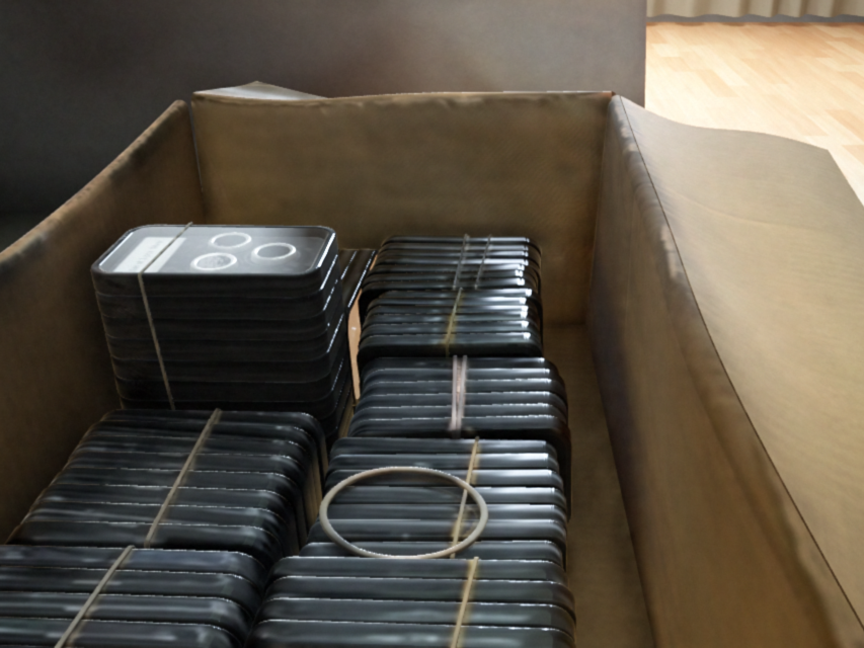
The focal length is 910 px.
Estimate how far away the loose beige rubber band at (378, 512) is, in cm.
28.7
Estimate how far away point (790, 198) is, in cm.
37.8
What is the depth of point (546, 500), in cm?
29.8
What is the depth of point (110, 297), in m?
0.335
